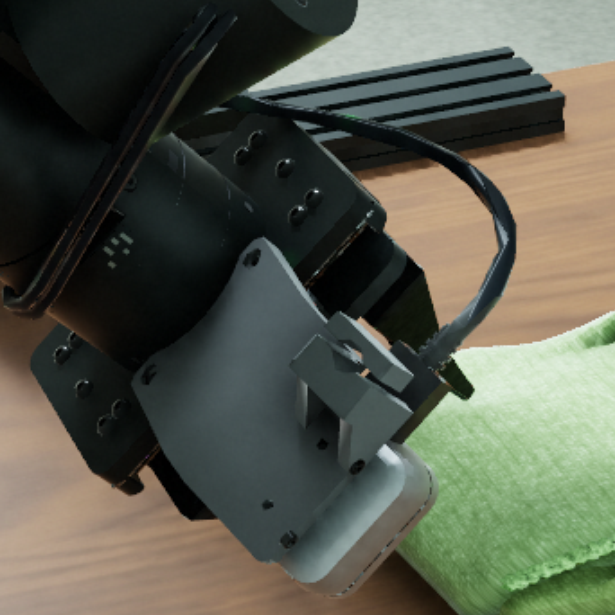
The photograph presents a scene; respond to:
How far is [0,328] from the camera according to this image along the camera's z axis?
774 millimetres

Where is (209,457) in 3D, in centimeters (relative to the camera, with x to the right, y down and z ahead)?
(-2.4, 3.7, 49.6)

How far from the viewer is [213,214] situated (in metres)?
0.516

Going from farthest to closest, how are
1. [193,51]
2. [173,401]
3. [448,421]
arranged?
[448,421]
[173,401]
[193,51]

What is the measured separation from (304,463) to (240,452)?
18 millimetres

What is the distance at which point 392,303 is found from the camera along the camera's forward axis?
0.535 m

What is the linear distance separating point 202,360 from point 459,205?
35.5 centimetres

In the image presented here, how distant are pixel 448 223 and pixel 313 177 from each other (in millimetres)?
308

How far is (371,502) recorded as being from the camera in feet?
1.592

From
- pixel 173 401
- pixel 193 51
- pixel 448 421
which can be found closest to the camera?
pixel 193 51

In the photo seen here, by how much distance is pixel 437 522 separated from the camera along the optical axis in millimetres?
615

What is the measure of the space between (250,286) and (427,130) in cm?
38.2

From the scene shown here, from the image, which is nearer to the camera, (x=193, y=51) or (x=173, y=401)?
(x=193, y=51)

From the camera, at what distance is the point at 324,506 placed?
0.485 m

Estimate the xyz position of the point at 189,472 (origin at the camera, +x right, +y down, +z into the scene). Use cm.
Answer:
(-2.9, 4.0, 49.8)

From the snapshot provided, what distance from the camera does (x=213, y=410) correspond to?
499mm

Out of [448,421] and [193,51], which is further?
[448,421]

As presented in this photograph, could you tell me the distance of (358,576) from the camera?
1.638ft

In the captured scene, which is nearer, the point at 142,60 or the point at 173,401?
the point at 142,60

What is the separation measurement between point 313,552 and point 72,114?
0.120m

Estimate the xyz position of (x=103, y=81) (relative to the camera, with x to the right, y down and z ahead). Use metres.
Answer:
(-0.045, -0.050, 0.450)

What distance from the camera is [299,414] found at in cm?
48.6

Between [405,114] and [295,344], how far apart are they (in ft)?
1.339
